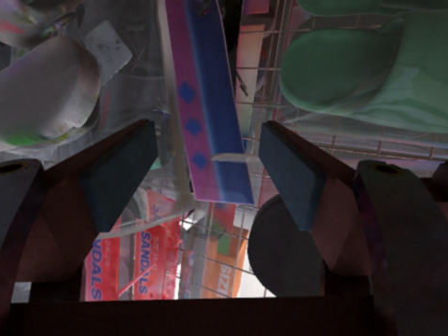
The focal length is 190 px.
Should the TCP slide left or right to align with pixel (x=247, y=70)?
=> Confirmed: right.
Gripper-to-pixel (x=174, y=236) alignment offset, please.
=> The move is 2.0in to the left and 6.4in down.
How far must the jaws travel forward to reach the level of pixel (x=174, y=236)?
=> 3.3in along the approach axis.
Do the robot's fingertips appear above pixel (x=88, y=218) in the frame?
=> Yes.
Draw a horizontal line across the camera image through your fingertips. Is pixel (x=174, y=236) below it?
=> Yes.
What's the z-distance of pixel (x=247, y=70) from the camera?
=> That's 12.6in.
